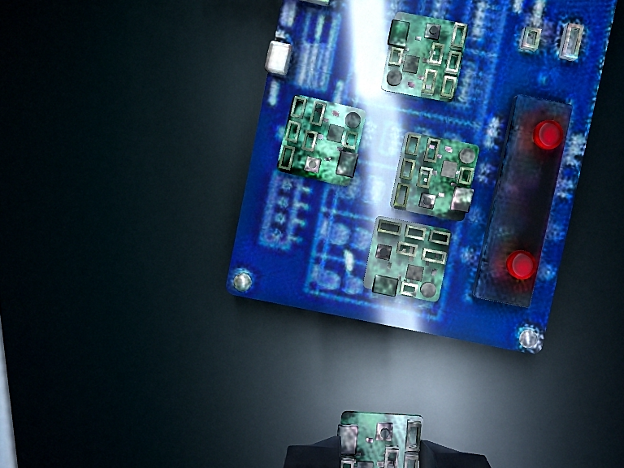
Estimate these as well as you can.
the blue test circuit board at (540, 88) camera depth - 255 mm.
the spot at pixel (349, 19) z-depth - 256 mm.
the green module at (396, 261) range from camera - 258 mm.
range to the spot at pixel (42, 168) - 281 mm.
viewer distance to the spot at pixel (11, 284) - 283 mm.
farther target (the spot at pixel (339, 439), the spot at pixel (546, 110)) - The spot at pixel (546, 110).
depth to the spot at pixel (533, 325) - 258 mm.
